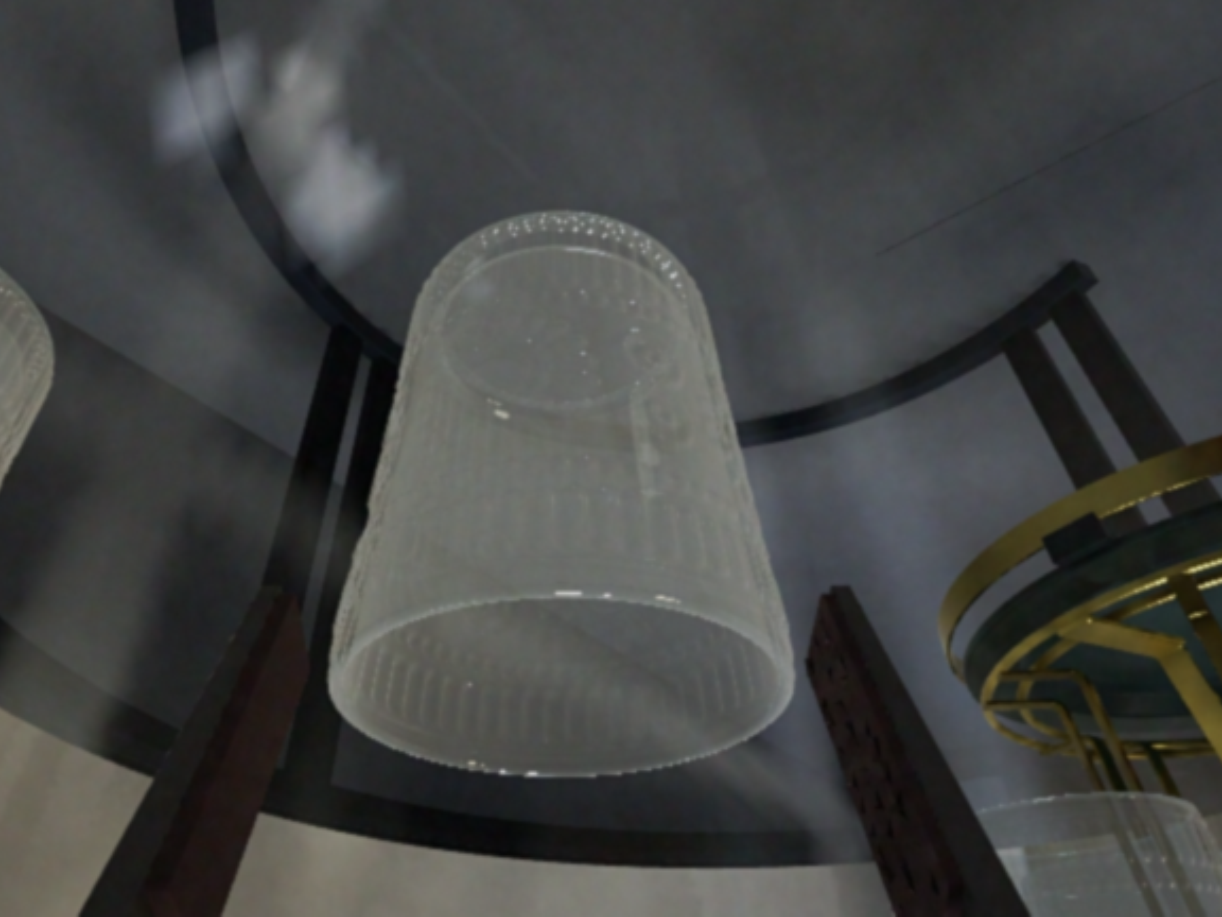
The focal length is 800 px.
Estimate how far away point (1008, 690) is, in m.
0.318
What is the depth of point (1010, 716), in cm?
33.8
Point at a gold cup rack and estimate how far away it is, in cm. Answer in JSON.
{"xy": [1027, 663], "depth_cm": 31.6}
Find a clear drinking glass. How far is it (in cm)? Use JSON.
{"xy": [518, 529], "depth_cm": 11.5}
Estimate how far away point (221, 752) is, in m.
0.115
